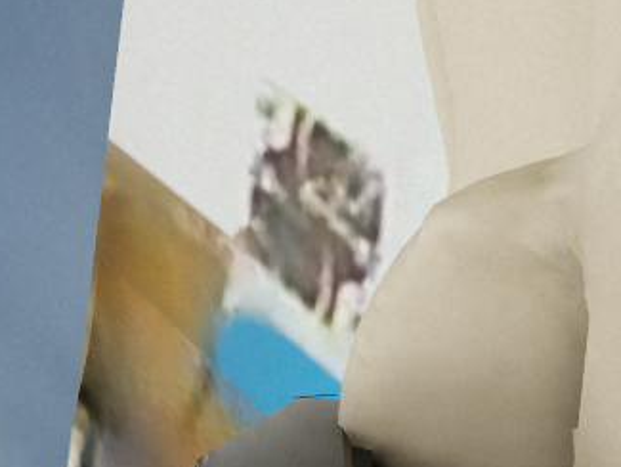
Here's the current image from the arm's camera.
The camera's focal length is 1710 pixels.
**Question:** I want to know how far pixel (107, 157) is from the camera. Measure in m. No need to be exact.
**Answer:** 0.56 m

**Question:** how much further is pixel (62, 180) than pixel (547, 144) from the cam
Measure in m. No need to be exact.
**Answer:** 0.54 m

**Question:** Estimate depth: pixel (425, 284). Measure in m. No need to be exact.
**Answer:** 0.09 m

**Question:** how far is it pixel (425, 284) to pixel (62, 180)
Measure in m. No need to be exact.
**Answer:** 0.62 m

